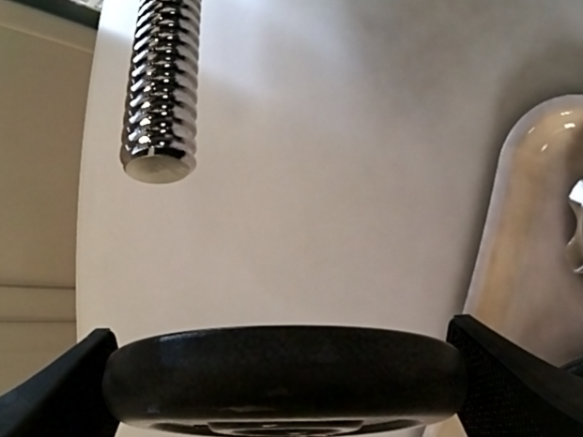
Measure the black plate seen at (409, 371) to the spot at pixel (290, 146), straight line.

190 millimetres

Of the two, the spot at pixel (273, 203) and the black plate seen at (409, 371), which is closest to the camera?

The black plate seen at (409, 371)

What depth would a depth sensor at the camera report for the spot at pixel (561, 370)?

81 millimetres

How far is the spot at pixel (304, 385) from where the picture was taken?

69 millimetres

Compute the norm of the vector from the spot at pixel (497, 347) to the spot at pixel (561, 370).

18 millimetres

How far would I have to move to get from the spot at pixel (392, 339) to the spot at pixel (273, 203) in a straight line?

182 millimetres

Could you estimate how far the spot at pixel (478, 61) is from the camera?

183 millimetres

